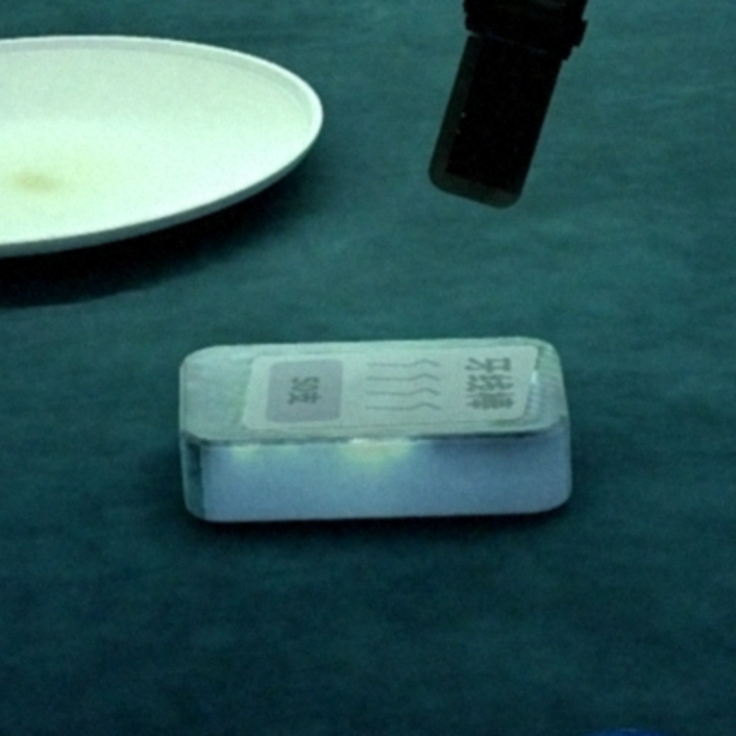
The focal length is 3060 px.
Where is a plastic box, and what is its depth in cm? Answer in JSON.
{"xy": [201, 504], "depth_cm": 76.0}
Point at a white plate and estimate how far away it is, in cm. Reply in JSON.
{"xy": [160, 105], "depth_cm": 104.4}
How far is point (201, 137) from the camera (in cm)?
101.6
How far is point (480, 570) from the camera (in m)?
0.732
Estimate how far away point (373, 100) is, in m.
1.059
